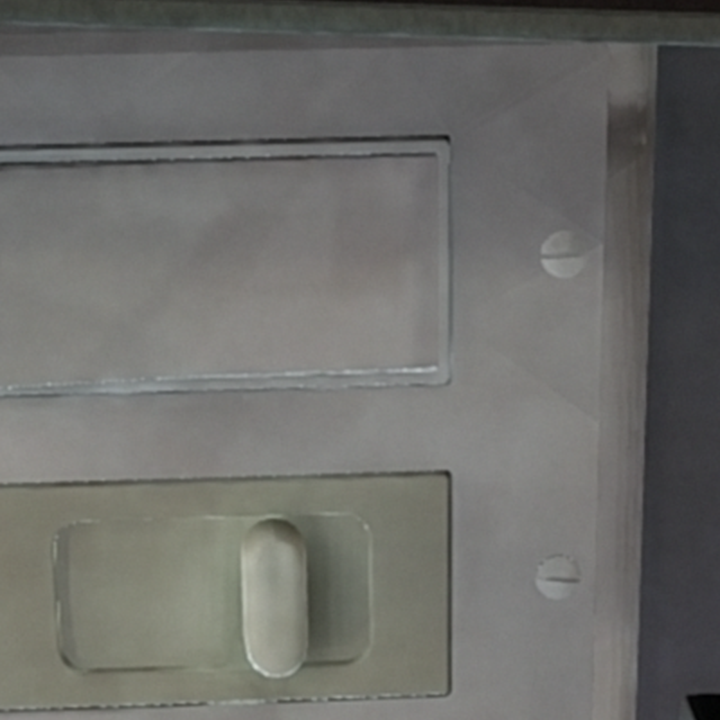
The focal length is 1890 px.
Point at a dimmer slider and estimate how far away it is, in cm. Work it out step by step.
Position in the image: (270, 598)
Endpoints: (272, 518), (277, 676)
Apparent size = √((277 - 272)² + (676 - 518)²) = 158 px
Physical size ≈ 2.2 cm
Distance from the camera = focal length · physical size / apparent size = 1890 · 2.2 / 158 = 26.3 cm
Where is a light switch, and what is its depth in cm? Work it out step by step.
Position in the image: (332, 240)
Endpoints: (200, 158), (208, 376)
Apparent size = √((208 - 200)² + (376 - 158)²) = 218 px
Physical size ≈ 2.9 cm
Distance from the camera = focal length · physical size / apparent size = 1890 · 2.9 / 218 = 25.1 cm
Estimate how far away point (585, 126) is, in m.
0.250
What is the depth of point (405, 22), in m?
0.191
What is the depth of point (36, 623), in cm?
26.5
